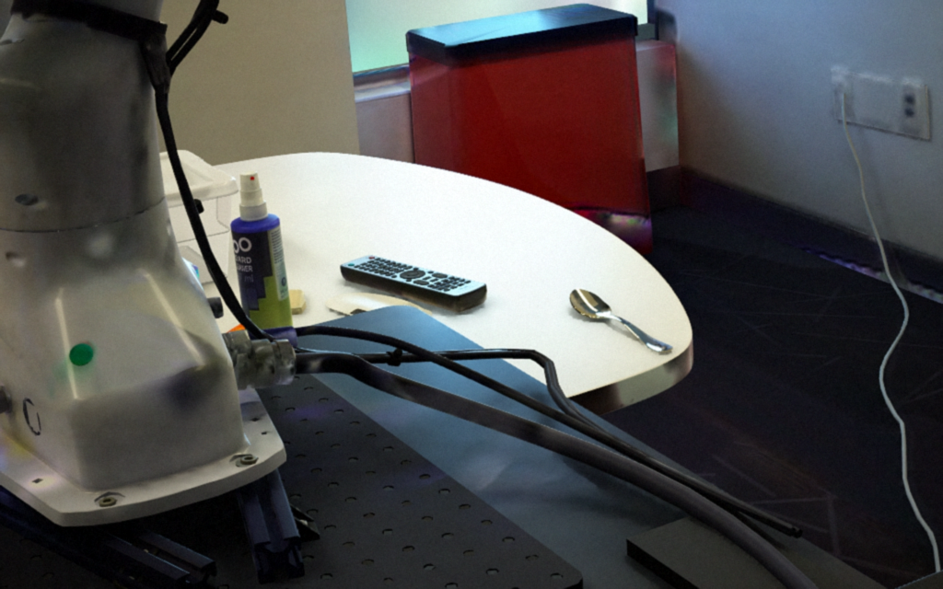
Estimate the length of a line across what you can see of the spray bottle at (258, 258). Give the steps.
Physical size ≈ 5.0 cm
Opposite edges: (235, 261), (284, 255)
Size in pixels = √((284 - 235)² + (261 - 255)²) = 49 px
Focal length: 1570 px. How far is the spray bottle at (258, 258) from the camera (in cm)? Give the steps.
Distance from the camera = focal length × physical size / size in pixels = 1570 × 5.0 / 49 = 160.2 cm
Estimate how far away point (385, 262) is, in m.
1.82
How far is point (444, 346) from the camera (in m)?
1.21
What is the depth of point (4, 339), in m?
0.92
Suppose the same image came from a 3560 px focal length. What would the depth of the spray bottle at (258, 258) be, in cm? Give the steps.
Distance from the camera = focal length × physical size / size in pixels = 3560 × 5.0 / 49 = 363.3 cm
